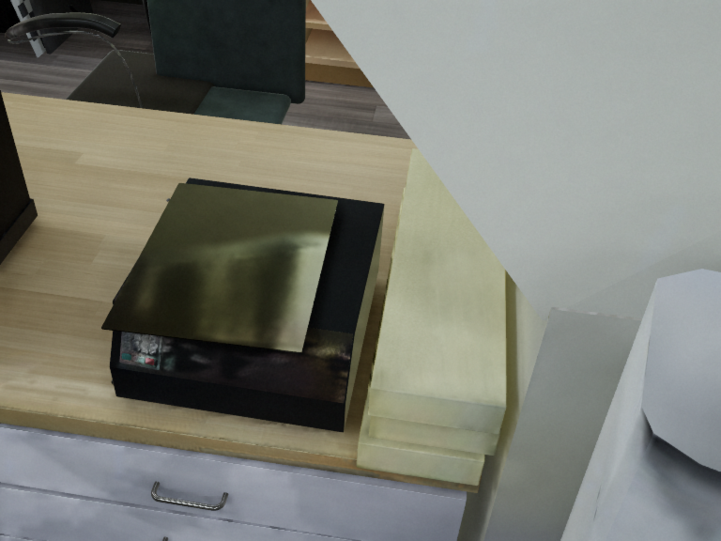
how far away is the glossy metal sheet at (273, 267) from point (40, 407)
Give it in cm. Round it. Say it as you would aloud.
Thirty-seven centimetres.
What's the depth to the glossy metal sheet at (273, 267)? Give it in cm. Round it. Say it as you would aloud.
One hundred four centimetres.
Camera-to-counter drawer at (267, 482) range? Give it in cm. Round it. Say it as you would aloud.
One hundred seven centimetres.
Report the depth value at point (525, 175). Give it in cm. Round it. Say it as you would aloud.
Seventy-one centimetres.
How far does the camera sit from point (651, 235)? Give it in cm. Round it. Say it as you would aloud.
Seventy-three centimetres.
